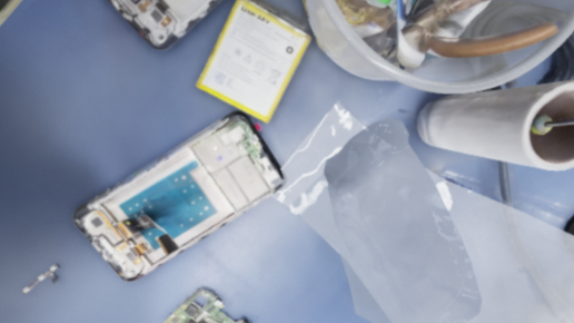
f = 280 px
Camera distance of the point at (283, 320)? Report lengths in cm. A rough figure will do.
26
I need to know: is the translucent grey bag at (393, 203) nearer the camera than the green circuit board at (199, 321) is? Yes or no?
Yes
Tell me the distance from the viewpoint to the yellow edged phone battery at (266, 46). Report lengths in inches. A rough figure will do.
8
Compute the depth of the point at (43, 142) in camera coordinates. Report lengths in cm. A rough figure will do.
21
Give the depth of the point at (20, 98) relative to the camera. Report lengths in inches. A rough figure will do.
8
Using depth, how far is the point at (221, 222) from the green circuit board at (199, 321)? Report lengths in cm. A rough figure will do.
9
